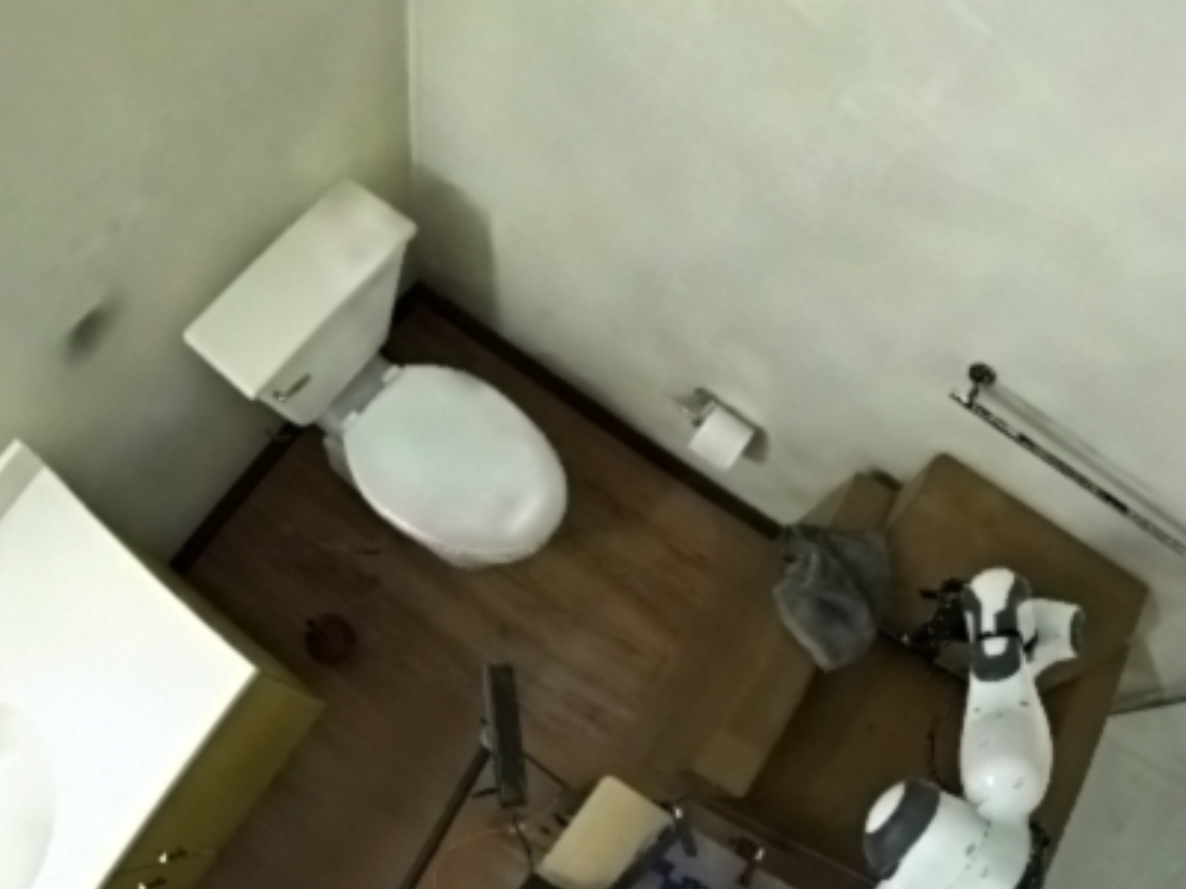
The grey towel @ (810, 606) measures 0.21 meters across.
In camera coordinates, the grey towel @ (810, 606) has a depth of 1.57 meters.
